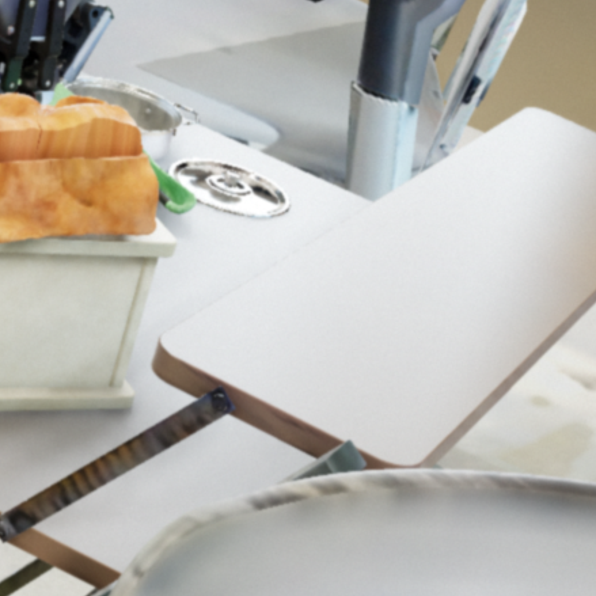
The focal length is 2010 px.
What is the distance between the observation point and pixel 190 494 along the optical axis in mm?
1130

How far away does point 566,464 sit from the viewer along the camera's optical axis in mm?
2881

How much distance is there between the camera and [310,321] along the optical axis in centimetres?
107.3

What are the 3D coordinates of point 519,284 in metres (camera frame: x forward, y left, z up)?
(1.209, -0.134, 0.008)

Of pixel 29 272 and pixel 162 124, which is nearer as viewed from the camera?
pixel 29 272

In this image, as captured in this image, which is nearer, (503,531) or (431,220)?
(503,531)

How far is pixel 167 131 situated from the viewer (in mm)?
1545

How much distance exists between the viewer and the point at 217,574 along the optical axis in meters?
0.719

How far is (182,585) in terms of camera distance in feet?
2.323

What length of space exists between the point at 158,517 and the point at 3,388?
129 mm

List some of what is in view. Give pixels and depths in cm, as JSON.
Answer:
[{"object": "orange-brown block", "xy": [31, 145], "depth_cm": 110.9}, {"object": "silver pot lid", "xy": [270, 201], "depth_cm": 155.5}, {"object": "cream box", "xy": [69, 352], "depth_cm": 117.0}]

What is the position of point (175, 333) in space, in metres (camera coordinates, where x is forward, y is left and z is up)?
(1.013, 0.061, -0.018)

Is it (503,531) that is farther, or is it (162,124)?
(162,124)

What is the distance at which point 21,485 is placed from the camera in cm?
109.0

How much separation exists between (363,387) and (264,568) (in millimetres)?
298

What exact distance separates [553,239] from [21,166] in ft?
1.233

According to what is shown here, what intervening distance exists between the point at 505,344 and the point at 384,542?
0.377m

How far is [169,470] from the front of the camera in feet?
3.766
